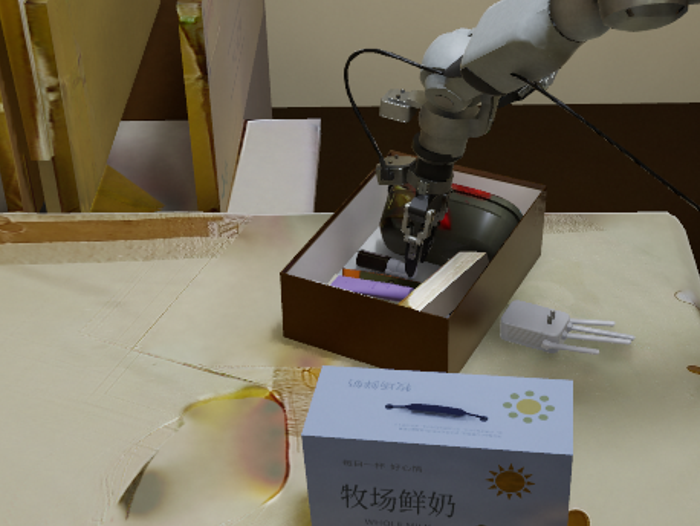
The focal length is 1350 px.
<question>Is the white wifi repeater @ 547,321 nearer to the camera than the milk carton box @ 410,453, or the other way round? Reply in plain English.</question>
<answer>the milk carton box</answer>
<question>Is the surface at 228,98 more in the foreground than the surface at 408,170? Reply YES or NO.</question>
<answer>NO.</answer>
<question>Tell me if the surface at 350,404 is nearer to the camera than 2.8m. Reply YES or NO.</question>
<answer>YES.</answer>
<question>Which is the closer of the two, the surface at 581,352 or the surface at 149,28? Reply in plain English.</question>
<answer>That would be the surface at 581,352.</answer>
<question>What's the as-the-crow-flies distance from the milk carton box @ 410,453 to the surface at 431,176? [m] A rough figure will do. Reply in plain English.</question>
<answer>About 0.5m apart.</answer>
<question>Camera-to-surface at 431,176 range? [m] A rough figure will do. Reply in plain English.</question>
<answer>Close to 1.8m.</answer>
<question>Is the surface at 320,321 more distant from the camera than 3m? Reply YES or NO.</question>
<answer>NO.</answer>
